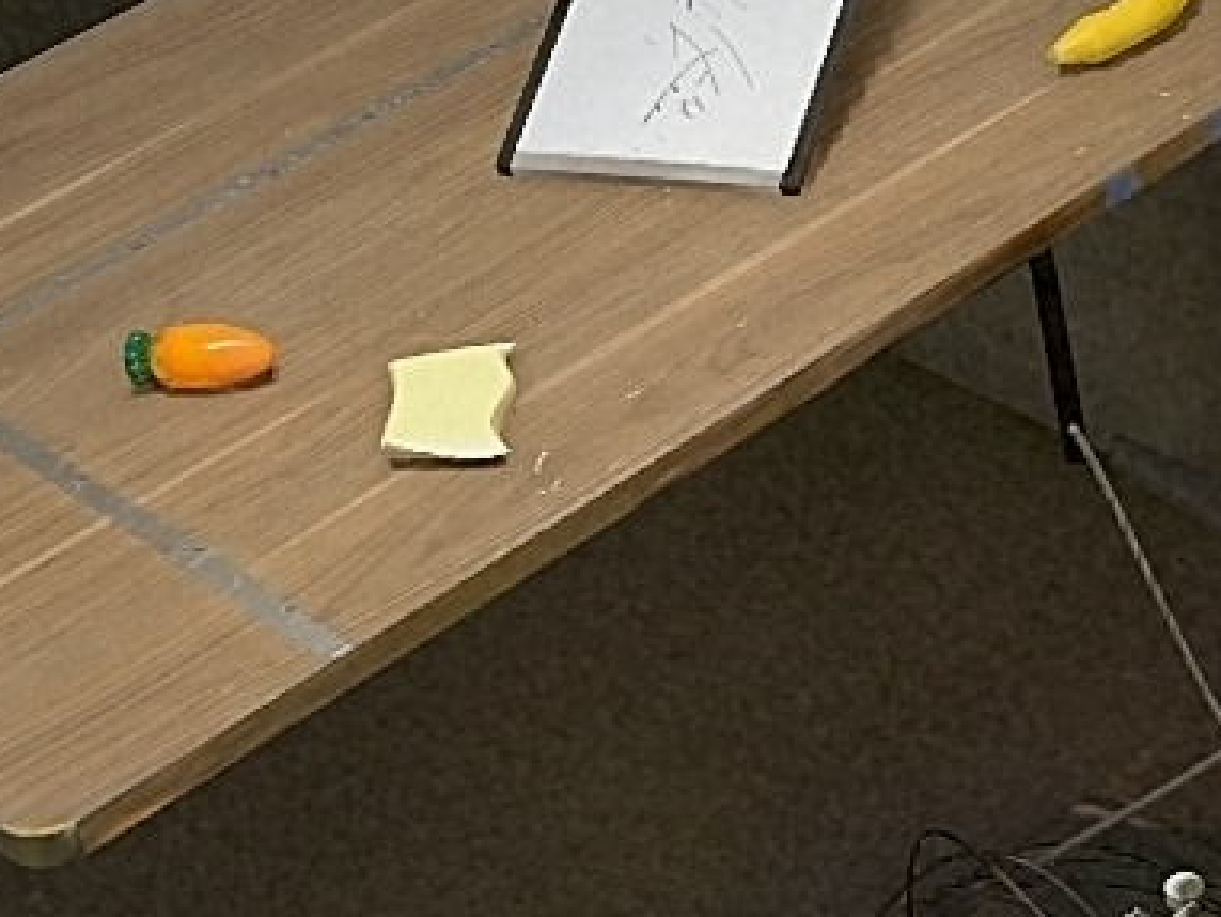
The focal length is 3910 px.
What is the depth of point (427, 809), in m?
3.480
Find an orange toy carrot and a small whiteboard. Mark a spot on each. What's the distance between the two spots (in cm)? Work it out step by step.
Orange toy carrot: at (187, 363), depth ≈ 241.0 cm
Small whiteboard: at (674, 84), depth ≈ 260.4 cm
Difference in the image plane ≈ 34.8 cm
Depth difference = 260.4 - 241.0 = 19.4 cm
Total distance = sqrt(difference in the image plane^2 + depth difference^2) = sqrt(34.8^2 + 19.4^2) = 39.8 cm
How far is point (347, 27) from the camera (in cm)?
277.1
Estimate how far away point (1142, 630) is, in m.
3.594
